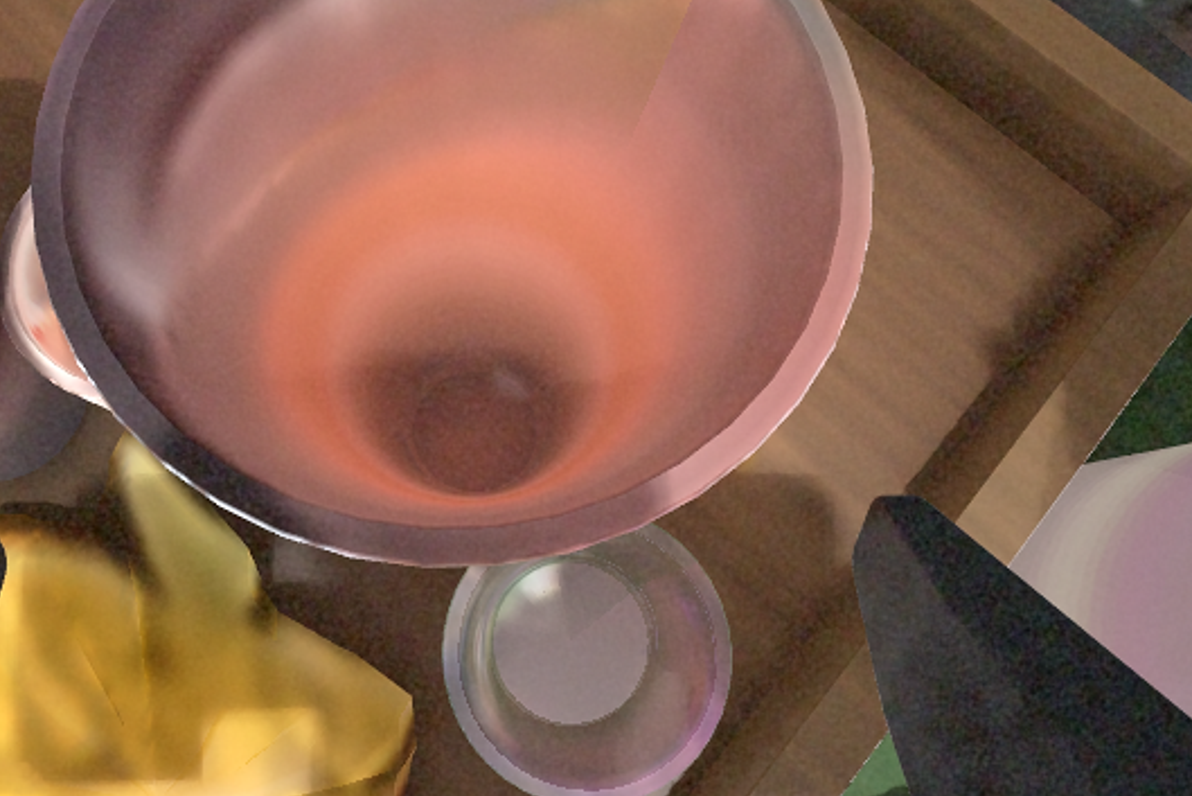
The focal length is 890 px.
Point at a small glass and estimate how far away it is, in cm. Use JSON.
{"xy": [575, 713], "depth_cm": 23.2}
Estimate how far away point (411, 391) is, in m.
0.240
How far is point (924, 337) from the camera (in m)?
0.261
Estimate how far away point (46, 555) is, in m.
0.223
